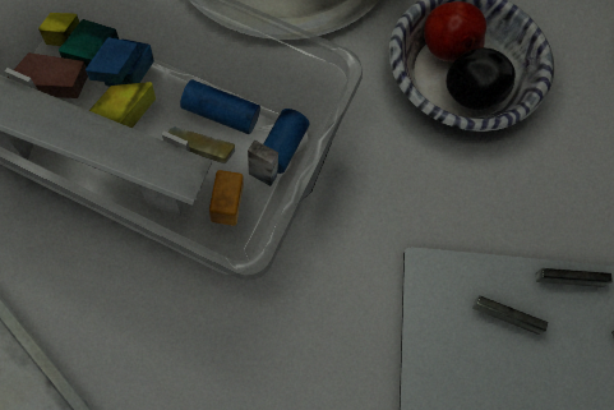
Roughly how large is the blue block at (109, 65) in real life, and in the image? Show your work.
Actual size ~ 4.4 cm
Edge pixels: (99, 81), (126, 40)
Apparent size = sqrt((126 - 99)**2 + (81 - 40)**2) = 49 px
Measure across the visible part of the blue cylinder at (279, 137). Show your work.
Actual size ~ 2.8 cm
Edge pixels: (269, 132), (297, 147)
Apparent size = sqrt((297 - 269)**2 + (147 - 132)**2) = 32 px
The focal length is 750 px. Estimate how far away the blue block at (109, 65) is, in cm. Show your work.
Depth = focal length * actual size / apparent size = 750 * 4.4 / 49 = 67.3 cm
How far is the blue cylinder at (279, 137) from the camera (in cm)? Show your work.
Depth = focal length * actual size / apparent size = 750 * 2.8 / 32 = 65.6 cm
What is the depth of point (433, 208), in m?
0.682
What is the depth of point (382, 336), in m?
0.638
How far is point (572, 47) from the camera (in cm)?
74.7
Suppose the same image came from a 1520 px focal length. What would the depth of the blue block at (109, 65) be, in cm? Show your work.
Depth = focal length * actual size / apparent size = 1520 * 4.4 / 49 = 136.5 cm
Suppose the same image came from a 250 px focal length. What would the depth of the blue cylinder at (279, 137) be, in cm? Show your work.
Depth = focal length * actual size / apparent size = 250 * 2.8 / 32 = 21.9 cm
